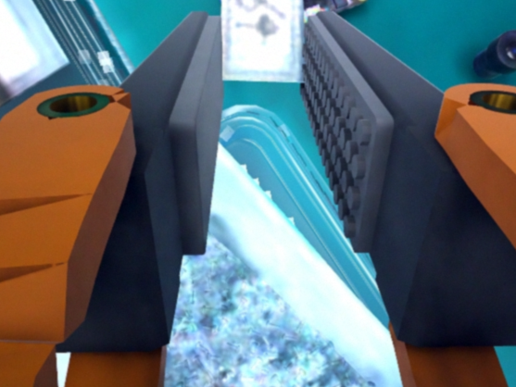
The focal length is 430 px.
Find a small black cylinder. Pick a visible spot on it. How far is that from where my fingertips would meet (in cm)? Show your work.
Where the fingertips would meet: pixel (262, 59), depth ≈ 10.5 cm
Small black cylinder: pixel (512, 51), depth ≈ 15.3 cm
Forward = object depth − fingertip depth = 15.3 − 10.5 = 4.8 cm
Right of the fingertips ≈ 9.1 cm
Down from the fingertips ≈ -1.6 cm
Total distance = √(forward² + right² + down²) = √(4.8² + 9.1² + (-1.6)²) = 10.4 cm
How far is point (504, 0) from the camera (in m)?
0.17
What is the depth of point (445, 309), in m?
0.04
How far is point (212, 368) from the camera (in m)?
0.15
